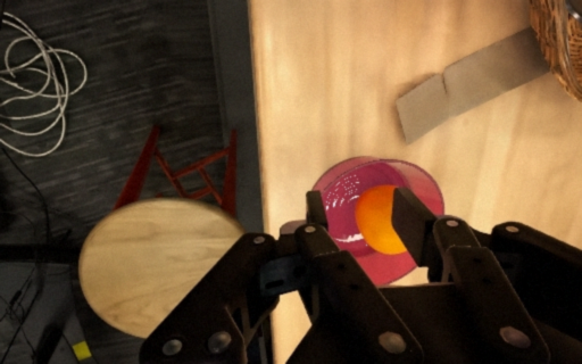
Seen from the camera, which is farther off, the cardboard strip at (x=475, y=82) or the stool at (x=144, y=237)?
=> stool
If you measured straight from the cardboard strip at (x=475, y=82) to point (x=25, y=189) with a ruler, what would you get? I need it in inches. Number only.
=> 57.8
Going by depth from the camera, is point (x=260, y=211) the nearer one relative to point (x=191, y=345)?
=> No.
